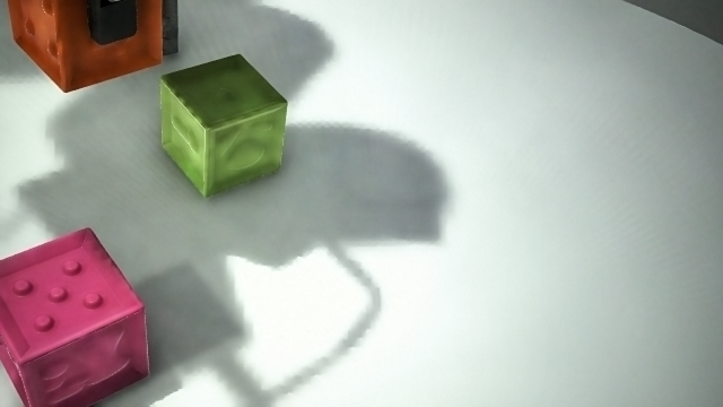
How much is the distance from the point at (279, 45) to the point at (512, 101)? Measure in centimeters. Answer in JSON.
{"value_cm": 17.8}

From the camera, how far is the point at (643, 199)? Measure in centimeters. Answer in JSON.
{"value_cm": 51.7}

How far away from the viewer does the green toy block @ (245, 117) sit? Measure in centimeters. Answer in JSON.
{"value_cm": 42.6}

Work out how far the point at (512, 101) is from the camera's viewpoint. Measure in centimeters. Answer in JSON.
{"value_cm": 57.4}

